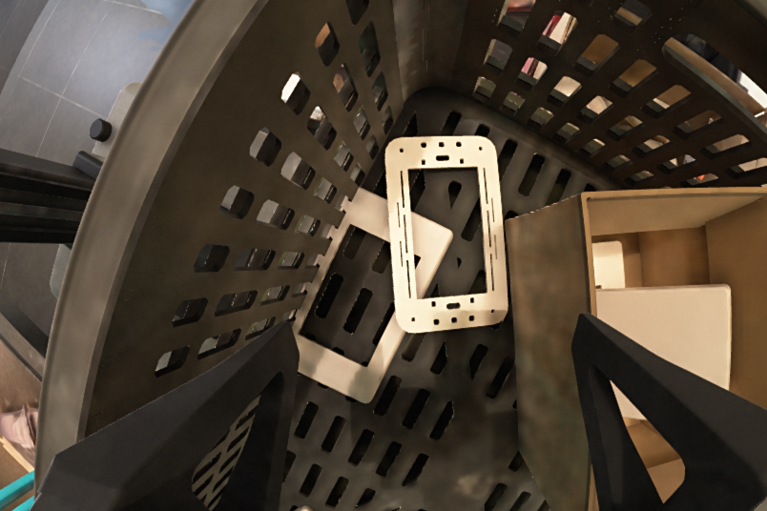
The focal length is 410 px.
Q: How far to the left or right of where the gripper is pointing is the spot at pixel (664,90)?
A: right: 9.5 centimetres
Q: Looking down the gripper's axis, how far ahead of the tips is the black plastic crate at pixel (442,7)?
A: about 10.7 centimetres
Q: How far in the gripper's pointing direction does the spot at pixel (664,90) lie beyond the fingertips?
A: about 7.1 centimetres
Q: The spot at pixel (491,453) sits on which side of the fingers, left or right?
A: right
